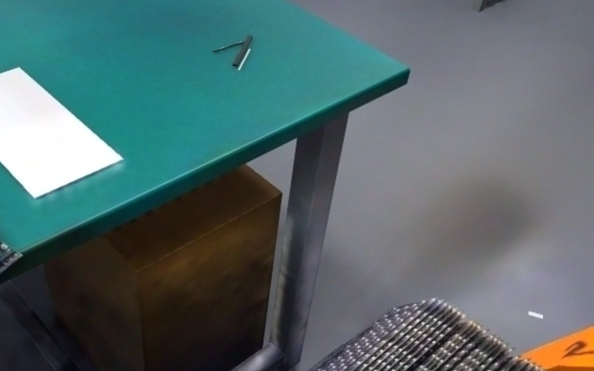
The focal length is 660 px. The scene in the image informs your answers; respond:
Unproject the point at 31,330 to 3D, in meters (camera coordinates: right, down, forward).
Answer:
(-0.556, 0.304, 1.341)

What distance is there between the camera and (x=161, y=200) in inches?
27.73

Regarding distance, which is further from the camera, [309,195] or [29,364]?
[29,364]

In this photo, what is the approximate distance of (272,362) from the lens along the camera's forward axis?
1354 mm

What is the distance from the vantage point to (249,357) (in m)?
1.404

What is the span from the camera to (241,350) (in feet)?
4.452

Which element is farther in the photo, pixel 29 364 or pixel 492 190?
pixel 492 190

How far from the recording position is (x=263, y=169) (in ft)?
6.401

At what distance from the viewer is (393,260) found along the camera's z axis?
5.663 feet

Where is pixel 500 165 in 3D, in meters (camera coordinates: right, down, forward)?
(0.626, -0.059, 2.091)

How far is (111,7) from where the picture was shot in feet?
3.241

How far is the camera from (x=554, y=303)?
167.4cm

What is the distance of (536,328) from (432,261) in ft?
0.969

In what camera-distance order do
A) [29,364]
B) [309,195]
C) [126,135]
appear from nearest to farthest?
1. [126,135]
2. [309,195]
3. [29,364]

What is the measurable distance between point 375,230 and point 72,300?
842 mm

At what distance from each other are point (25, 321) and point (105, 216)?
33.05 inches

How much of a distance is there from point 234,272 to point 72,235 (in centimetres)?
55.3

